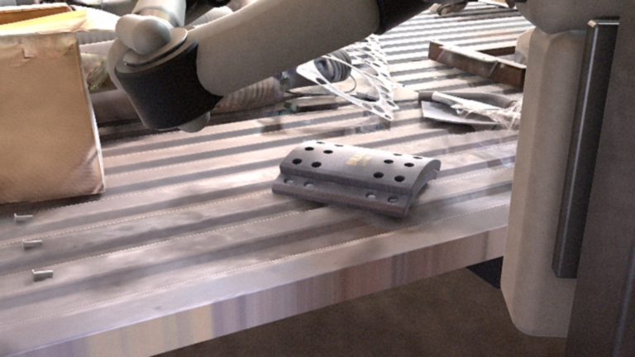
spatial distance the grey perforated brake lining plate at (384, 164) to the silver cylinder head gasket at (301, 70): 14 inches
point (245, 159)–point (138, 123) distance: 11 inches
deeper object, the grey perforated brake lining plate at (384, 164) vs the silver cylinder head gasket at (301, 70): the silver cylinder head gasket
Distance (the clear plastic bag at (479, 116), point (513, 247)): 22 inches
